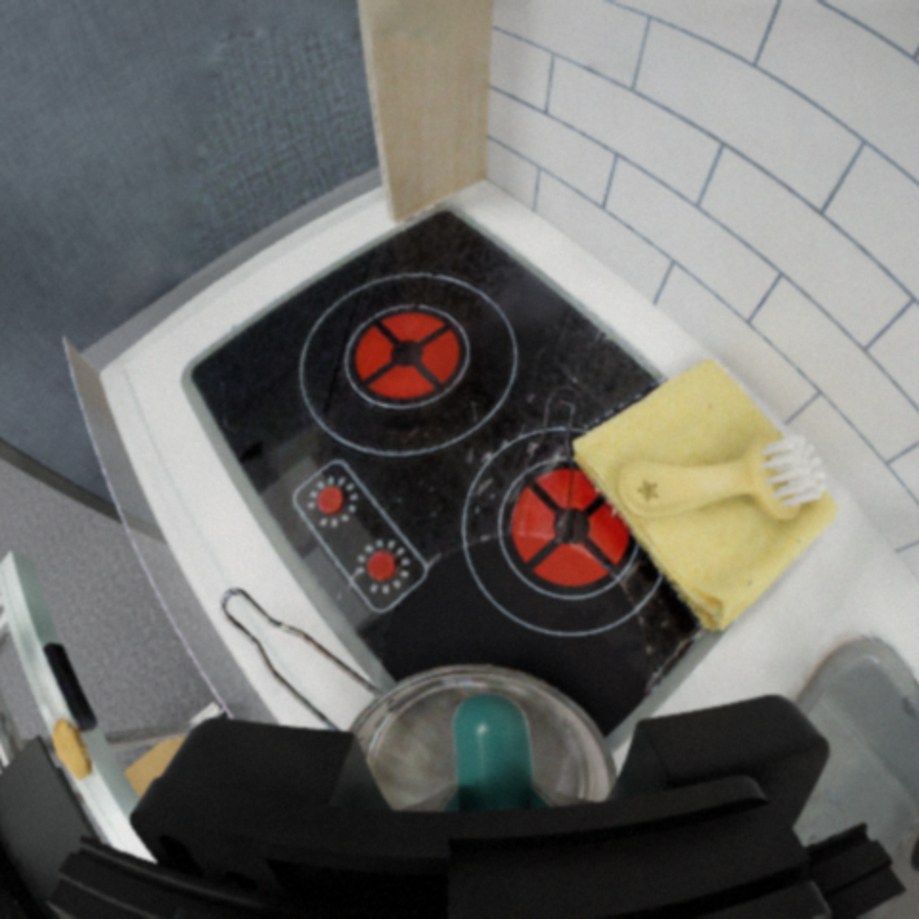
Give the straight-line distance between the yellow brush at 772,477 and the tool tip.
About 165 mm from the yellow brush at 772,477.
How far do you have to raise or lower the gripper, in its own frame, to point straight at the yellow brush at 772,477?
It's 84 mm up in the gripper's frame.
